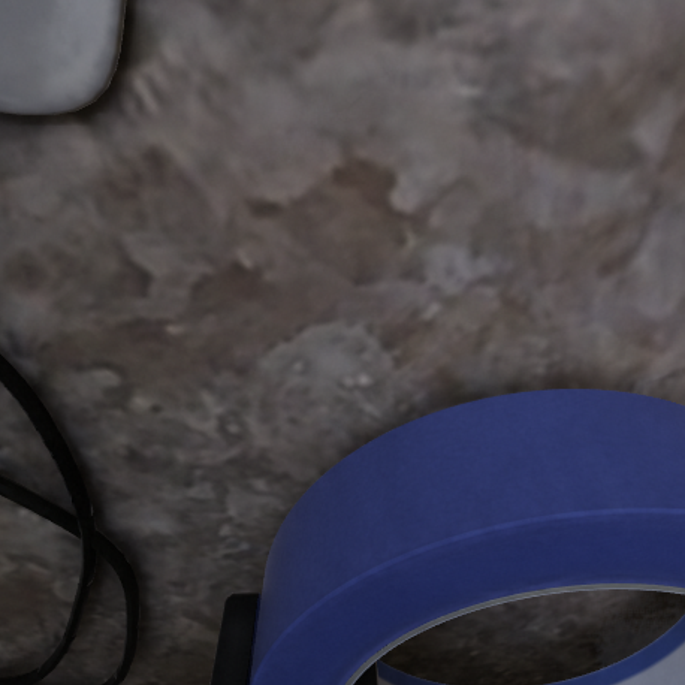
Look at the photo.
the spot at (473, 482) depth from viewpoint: 78 mm
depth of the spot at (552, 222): 97 mm
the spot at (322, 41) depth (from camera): 82 mm
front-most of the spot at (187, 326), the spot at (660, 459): the spot at (660, 459)
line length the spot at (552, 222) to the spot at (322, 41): 48 mm
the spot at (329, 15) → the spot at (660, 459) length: 78 mm
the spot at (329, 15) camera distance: 80 mm
